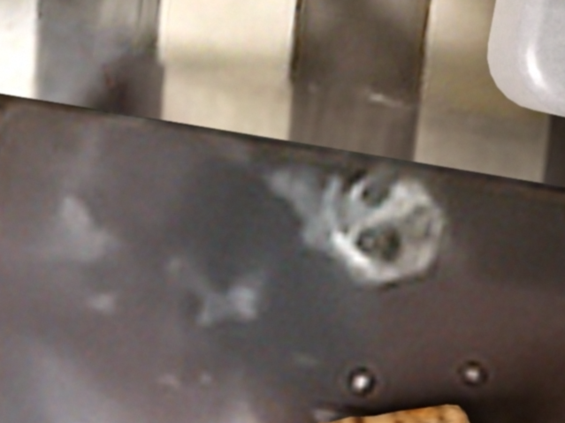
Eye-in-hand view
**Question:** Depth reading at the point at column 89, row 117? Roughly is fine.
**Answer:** Approximately 21 centimetres.

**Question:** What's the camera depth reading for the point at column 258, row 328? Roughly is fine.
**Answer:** Approximately 22 centimetres.

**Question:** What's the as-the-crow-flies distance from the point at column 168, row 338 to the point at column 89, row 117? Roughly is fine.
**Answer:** Approximately 5 centimetres.

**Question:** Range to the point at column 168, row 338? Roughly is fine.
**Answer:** Approximately 22 centimetres.

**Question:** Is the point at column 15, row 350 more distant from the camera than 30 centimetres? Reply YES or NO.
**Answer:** NO.

